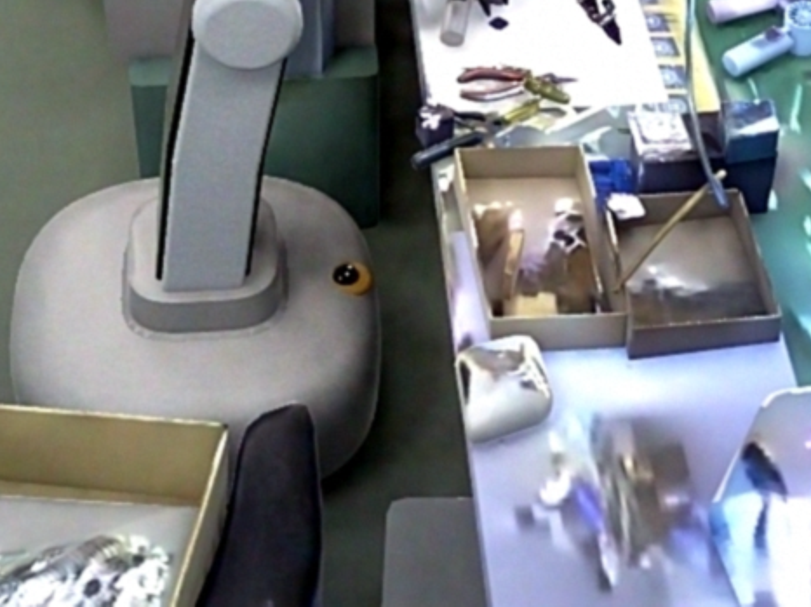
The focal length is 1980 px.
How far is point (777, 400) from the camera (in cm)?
220.4
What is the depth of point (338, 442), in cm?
296.0
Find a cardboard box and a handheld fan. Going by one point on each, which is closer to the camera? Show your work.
Cardboard box: pixel (571, 270), depth ≈ 237.3 cm
Handheld fan: pixel (738, 61), depth ≈ 264.9 cm
Depths: 237.3 < 264.9
Closer to the camera: cardboard box
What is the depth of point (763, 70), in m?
2.684
